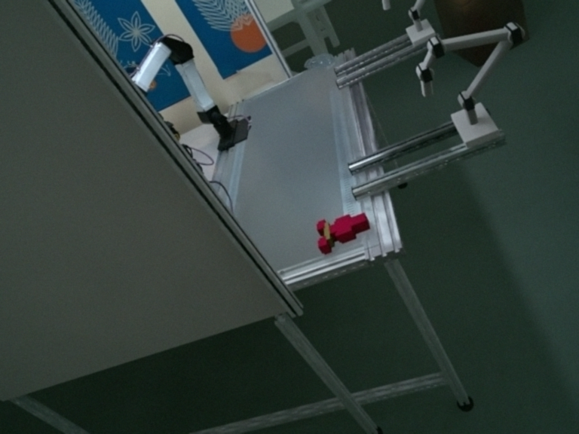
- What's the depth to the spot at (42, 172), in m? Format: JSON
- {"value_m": 0.95}
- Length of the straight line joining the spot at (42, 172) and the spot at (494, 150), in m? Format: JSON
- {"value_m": 2.06}
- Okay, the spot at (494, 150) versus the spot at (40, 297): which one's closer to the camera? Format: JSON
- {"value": "spot at (40, 297)"}
